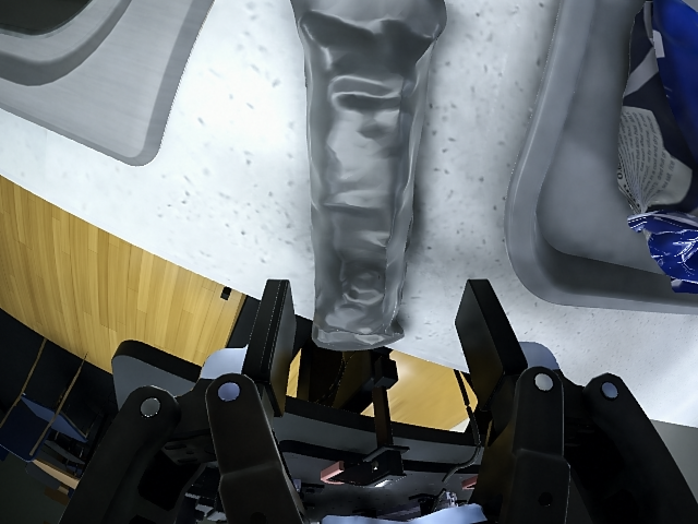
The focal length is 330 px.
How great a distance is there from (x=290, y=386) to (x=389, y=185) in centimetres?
174.2

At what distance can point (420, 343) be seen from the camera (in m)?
0.174

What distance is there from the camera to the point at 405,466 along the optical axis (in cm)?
27.8

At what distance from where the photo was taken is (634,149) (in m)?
0.090

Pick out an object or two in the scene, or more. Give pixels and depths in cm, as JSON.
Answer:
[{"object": "foil-wrapped bar", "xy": [381, 123], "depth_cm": 9.0}]

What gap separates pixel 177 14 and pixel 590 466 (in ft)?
0.610

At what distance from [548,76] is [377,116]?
0.188 feet

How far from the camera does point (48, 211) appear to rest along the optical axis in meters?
1.016

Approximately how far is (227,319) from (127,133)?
1.375m

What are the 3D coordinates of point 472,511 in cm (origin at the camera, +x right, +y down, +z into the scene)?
(2.3, 4.5, 4.5)

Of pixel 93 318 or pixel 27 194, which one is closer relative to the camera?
pixel 27 194

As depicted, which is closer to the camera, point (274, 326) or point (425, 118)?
point (274, 326)

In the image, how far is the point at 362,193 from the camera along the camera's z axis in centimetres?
10.3

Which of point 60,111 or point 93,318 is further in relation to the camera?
point 93,318

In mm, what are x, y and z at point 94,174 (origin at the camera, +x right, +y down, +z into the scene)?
(-113, -39, 113)

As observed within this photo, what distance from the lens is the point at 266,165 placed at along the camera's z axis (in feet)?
0.381

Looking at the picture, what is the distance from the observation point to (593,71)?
87 mm

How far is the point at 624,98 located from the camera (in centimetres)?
8.5
